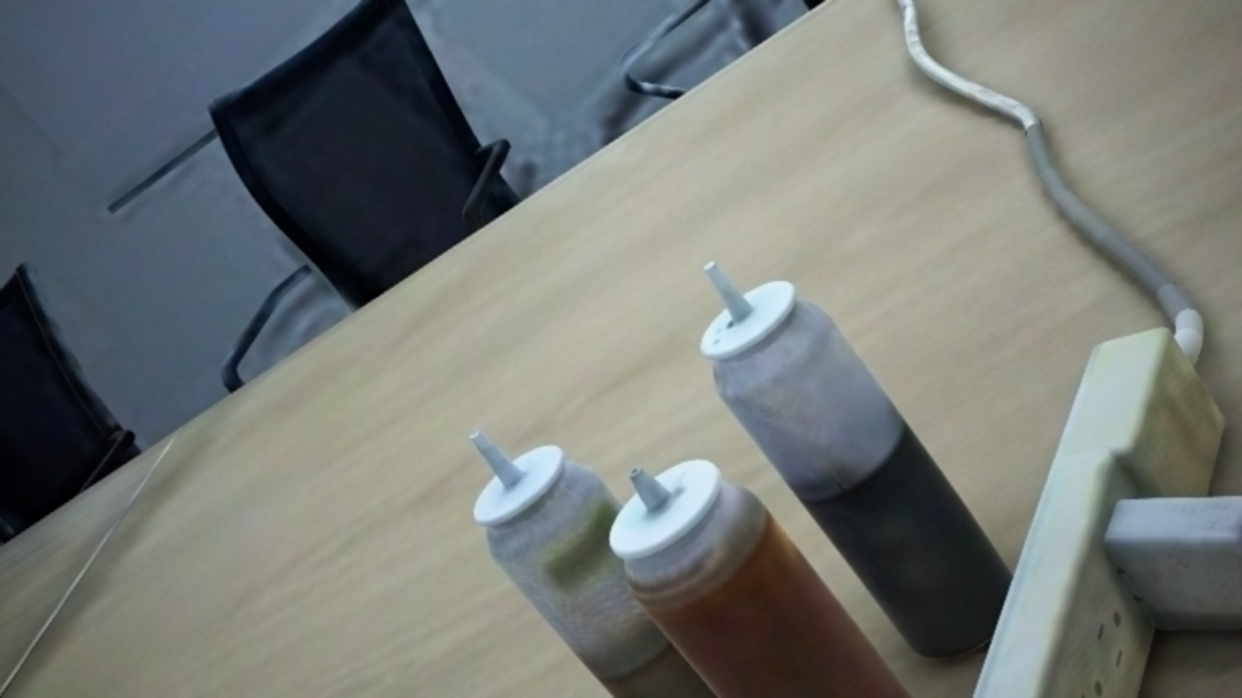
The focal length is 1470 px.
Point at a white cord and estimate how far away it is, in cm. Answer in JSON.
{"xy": [942, 73], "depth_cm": 101.4}
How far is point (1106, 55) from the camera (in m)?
0.909
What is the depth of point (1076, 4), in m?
1.012
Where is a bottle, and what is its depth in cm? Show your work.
Pixel: (836, 435)
Opposite edges: (818, 524), (924, 446)
Span in pixels = √((924 - 818)² + (524 - 446)²) = 132 px
Actual span ≈ 4.8 cm
Depth = focal length · actual span / span in pixels = 1470 · 4.8 / 132 = 53.5 cm
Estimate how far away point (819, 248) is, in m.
0.950
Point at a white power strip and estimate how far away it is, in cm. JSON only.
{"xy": [1071, 626], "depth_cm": 45.5}
